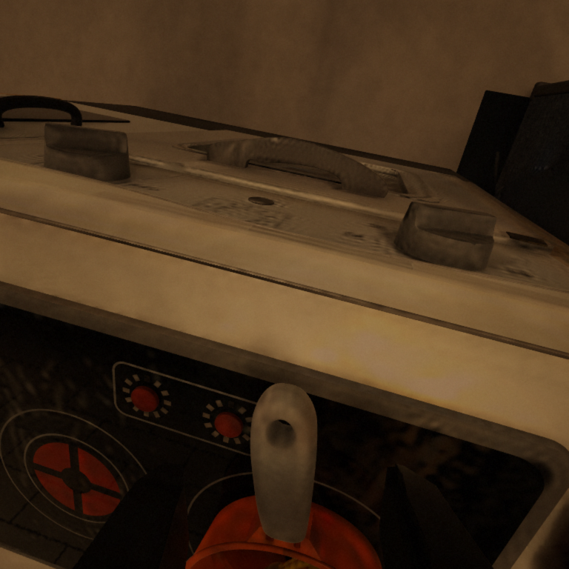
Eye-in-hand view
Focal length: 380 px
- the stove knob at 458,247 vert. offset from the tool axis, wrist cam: 5.3 cm up
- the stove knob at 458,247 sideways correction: 7.1 cm right
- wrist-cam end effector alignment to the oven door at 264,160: 1.4 cm left, 8.5 cm up
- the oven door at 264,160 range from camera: 26.2 cm
